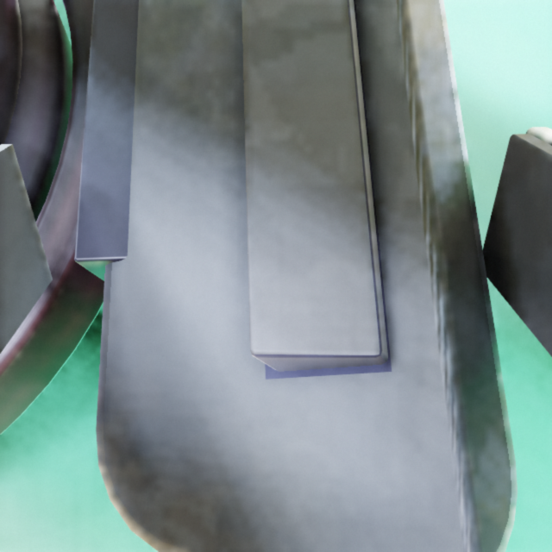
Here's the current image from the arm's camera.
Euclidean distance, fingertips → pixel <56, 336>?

62 mm

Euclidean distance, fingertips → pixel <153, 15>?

54 mm

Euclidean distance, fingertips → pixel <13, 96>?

66 mm

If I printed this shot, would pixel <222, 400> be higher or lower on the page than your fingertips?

lower

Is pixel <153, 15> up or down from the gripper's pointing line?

up

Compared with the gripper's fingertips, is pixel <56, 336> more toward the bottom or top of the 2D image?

bottom

